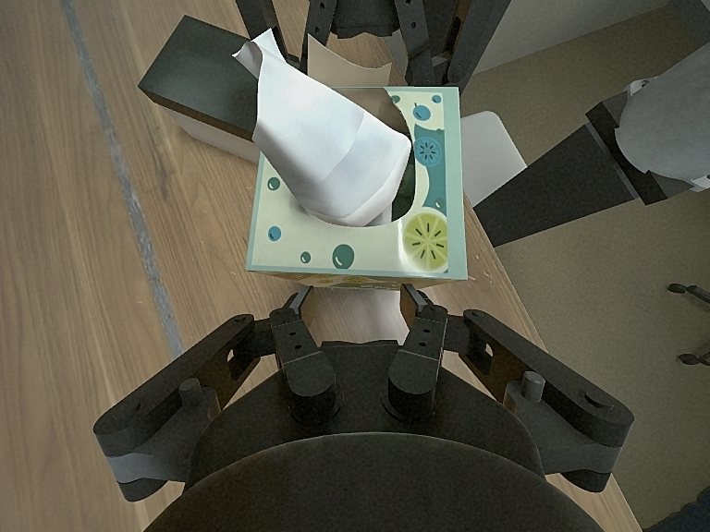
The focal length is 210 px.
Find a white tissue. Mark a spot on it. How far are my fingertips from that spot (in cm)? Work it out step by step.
Where the fingertips would meet: pixel (357, 298), depth ≈ 15.2 cm
White tissue: pixel (356, 159), depth ≈ 8.5 cm
Forward = object depth − fingertip depth = 8.5 − 15.2 = -6.7 cm
Right of the fingertips ≈ -0.1 cm
Down from the fingertips ≈ -6.6 cm
Total distance = √(forward² + right² + down²) = √((-6.7)² + (-0.1)² + (-6.6)²) = 9.4 cm
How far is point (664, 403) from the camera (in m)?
1.091
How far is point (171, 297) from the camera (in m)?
0.296
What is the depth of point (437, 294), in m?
0.296
